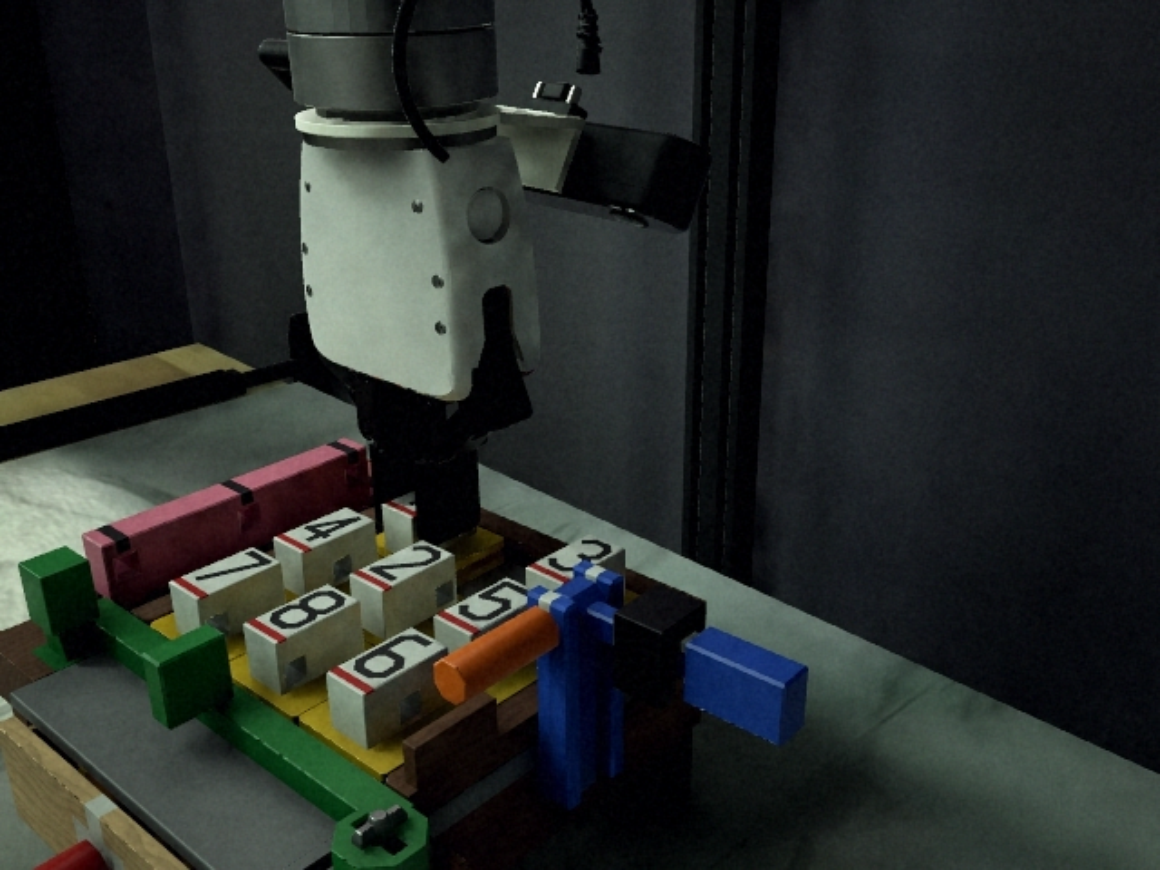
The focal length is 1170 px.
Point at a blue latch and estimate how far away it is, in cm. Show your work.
Position in the image: (747, 695)
Endpoints: (676, 657), (804, 710)
Size in the image = sqrt((804 - 676)^2 + (710 - 657)^2) = 139 px
Actual size ≈ 4.3 cm
Depth = focal length * actual size / size in the image = 1170 * 4.3 / 139 = 36.2 cm
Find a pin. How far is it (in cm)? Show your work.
Position in the image: (473, 664)
Endpoints: (438, 689), (554, 620)
Size in the image = sqrt((554 - 438)^2 + (689 - 620)^2) = 135 px
Actual size ≈ 4.4 cm
Depth = focal length * actual size / size in the image = 1170 * 4.4 / 135 = 38.1 cm
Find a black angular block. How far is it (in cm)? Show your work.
Position in the image: (667, 609)
Endpoints: (629, 695), (671, 589)
Size in the image = sqrt((671 - 629)^2 + (695 - 589)^2) = 114 px
Actual size ≈ 3.6 cm
Depth = focal length * actual size / size in the image = 1170 * 3.6 / 114 = 36.9 cm
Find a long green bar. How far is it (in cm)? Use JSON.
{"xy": [165, 664], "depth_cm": 39.1}
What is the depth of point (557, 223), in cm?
75.0
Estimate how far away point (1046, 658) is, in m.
0.574
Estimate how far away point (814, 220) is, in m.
0.604
